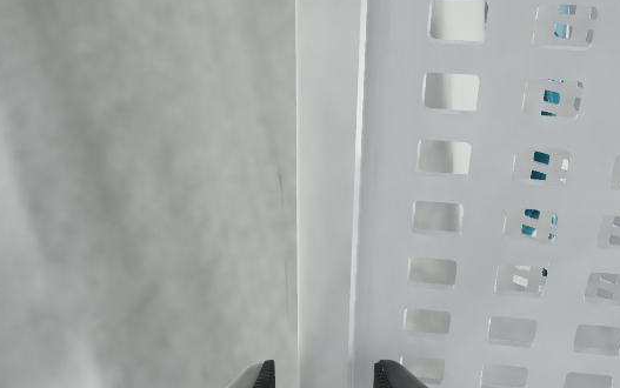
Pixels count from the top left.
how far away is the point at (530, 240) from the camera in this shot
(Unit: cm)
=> Close to 11.7 centimeters.
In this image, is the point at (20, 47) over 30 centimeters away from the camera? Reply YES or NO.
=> NO
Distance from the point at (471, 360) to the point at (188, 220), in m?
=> ~0.069 meters
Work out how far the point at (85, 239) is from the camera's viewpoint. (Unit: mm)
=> About 136 millimeters.
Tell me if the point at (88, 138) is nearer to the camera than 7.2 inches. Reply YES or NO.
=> YES
